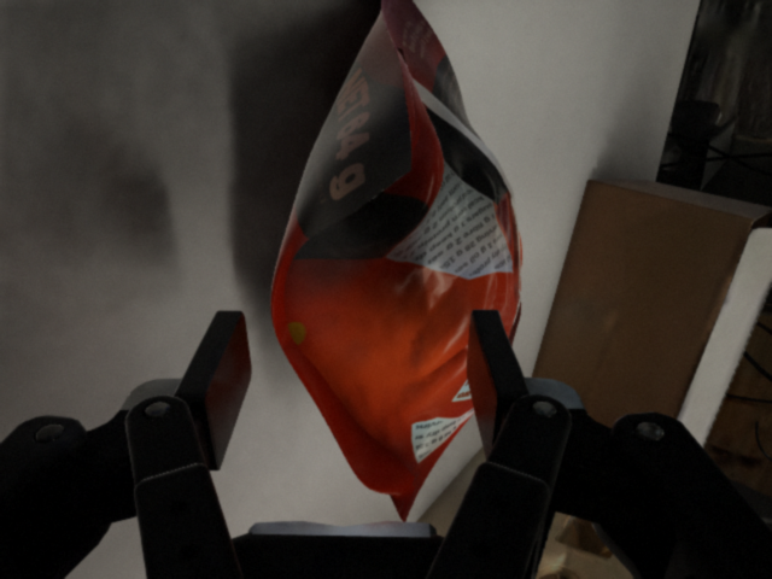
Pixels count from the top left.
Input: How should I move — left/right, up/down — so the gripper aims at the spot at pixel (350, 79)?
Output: 0.5 centimetres to the left, 5.5 centimetres up
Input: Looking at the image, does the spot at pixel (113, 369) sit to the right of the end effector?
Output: No
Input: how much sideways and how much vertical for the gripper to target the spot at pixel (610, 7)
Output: 15.9 centimetres to the right, 6.0 centimetres up
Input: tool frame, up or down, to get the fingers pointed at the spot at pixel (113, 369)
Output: Down
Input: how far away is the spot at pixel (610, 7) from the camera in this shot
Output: 40.8 centimetres
